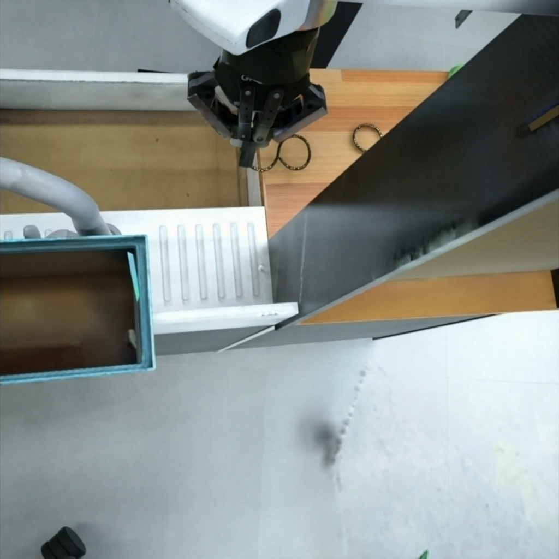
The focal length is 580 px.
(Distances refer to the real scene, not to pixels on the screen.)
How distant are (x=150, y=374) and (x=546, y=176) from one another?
1.007 m

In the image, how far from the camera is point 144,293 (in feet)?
1.386

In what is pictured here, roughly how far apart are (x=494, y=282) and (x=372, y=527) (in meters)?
0.703

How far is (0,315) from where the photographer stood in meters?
0.453

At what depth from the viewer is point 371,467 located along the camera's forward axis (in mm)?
1190

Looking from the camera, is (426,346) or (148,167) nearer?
(148,167)

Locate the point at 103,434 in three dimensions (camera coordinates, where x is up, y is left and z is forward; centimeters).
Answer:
(-29.0, 32.8, 108.8)

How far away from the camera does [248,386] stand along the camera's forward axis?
1163 millimetres

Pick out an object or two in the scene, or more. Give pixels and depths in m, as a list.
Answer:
- metal hook (275, 161): 0.605 m
- faucet (47, 191): 0.370 m

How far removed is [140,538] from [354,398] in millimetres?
489

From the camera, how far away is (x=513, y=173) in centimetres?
22.2

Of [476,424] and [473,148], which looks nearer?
[473,148]

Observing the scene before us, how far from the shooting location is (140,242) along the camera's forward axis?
1.412 ft

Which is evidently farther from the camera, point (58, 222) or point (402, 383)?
point (402, 383)

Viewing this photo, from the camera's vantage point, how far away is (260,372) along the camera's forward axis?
117.3 cm

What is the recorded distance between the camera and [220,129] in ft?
1.769

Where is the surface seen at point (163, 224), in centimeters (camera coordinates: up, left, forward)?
(5.7, 11.9, 59.8)

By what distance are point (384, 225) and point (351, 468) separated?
946mm
